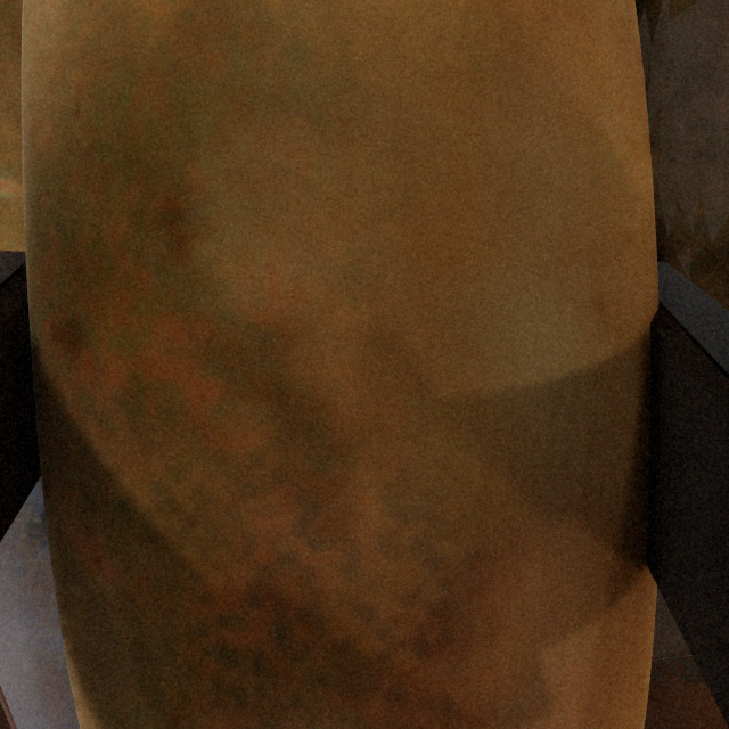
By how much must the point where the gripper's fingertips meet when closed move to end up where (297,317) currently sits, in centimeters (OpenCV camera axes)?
(-0.1, 0.0, -2.8)

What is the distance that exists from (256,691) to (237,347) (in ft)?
0.070

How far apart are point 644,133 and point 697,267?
0.436 feet

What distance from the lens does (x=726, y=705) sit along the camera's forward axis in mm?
47

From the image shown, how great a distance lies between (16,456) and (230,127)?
31mm

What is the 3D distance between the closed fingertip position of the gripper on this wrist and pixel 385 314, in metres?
0.028

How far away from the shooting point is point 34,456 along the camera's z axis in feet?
0.212

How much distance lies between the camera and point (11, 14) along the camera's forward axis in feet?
0.527

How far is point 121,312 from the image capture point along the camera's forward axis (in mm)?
51

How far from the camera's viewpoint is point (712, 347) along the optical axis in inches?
2.24

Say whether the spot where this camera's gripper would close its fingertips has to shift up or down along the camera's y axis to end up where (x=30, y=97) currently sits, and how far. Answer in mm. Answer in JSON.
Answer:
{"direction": "up", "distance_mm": 17}

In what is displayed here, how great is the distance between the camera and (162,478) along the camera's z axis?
5.0cm

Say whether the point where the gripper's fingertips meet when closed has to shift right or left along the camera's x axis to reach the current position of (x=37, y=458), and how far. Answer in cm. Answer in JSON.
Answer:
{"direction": "left", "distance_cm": 2.3}

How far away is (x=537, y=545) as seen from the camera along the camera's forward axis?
0.168 feet

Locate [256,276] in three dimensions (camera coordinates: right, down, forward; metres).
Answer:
(-0.006, -0.005, 0.048)

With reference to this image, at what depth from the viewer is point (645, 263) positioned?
2.31 inches

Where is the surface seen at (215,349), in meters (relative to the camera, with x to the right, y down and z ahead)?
(-0.009, -0.001, 0.049)

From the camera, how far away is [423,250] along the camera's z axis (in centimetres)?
4.8

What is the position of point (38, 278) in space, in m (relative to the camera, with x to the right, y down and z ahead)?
(-0.023, -0.006, 0.058)

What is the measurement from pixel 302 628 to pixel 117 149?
0.032 m
